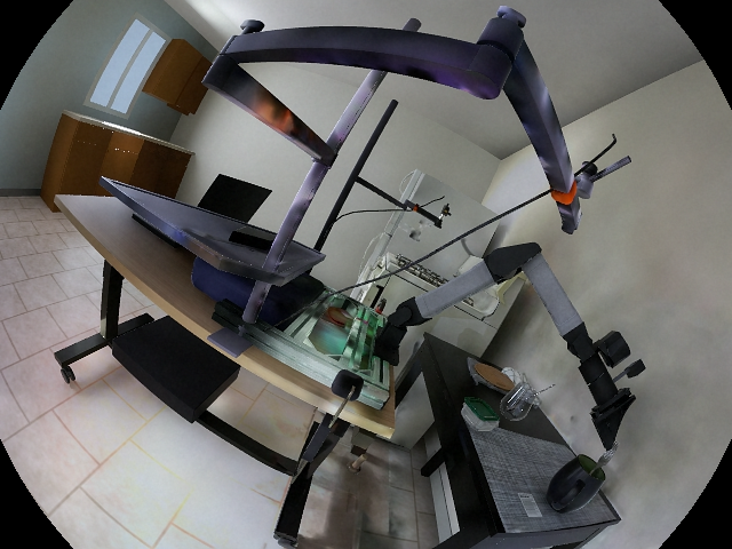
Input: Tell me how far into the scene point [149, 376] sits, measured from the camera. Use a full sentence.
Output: From where the picture was taken, point [149, 376] is about 772 mm away.
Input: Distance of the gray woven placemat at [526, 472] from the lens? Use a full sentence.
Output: The camera is separated from the gray woven placemat at [526, 472] by 419 mm.
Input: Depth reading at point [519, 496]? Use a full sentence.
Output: The estimated depth of point [519, 496] from the camera is 338 mm.
